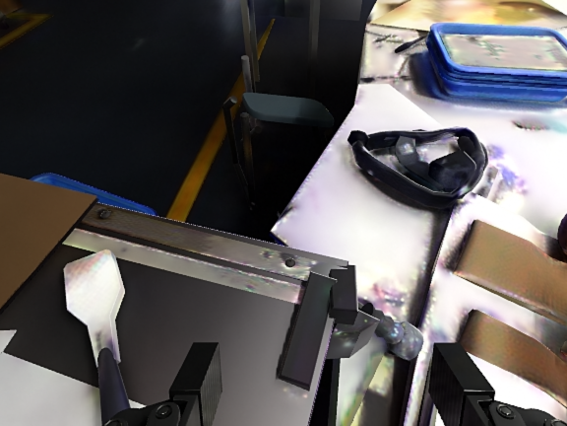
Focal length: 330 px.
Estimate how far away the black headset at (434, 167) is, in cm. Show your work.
Actual size ≈ 16.3 cm
Edge pixels: (364, 170), (487, 165)
Size in the image = √((487 - 364)² + (170 - 165)²) = 123 px
Distance from the camera = focal length × actual size / size in the image = 330 × 16.3 / 123 = 43.7 cm
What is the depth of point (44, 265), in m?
0.277
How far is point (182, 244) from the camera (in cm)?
29.2
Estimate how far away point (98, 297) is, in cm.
25.0
